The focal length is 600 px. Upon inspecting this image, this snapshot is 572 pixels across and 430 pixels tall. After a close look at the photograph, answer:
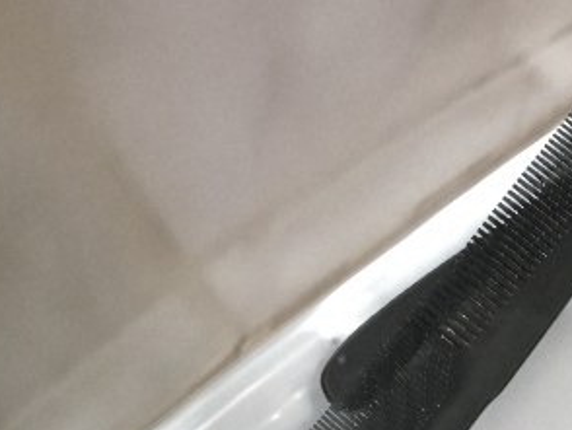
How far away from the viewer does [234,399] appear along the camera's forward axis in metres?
0.154

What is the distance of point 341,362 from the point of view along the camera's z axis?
14.8 cm

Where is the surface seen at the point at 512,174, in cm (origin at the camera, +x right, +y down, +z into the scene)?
(6.9, -1.4, 17.5)

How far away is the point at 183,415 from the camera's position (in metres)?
0.154

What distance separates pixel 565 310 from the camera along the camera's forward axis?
0.152 meters

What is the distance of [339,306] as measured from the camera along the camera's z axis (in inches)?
6.39

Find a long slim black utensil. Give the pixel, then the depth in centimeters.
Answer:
(360,347), 14.9 centimeters

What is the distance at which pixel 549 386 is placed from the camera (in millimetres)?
142

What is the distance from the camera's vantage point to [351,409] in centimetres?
14.1

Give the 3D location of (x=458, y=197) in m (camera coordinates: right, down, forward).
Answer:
(0.052, -0.006, 0.175)

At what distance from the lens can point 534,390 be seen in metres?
0.143
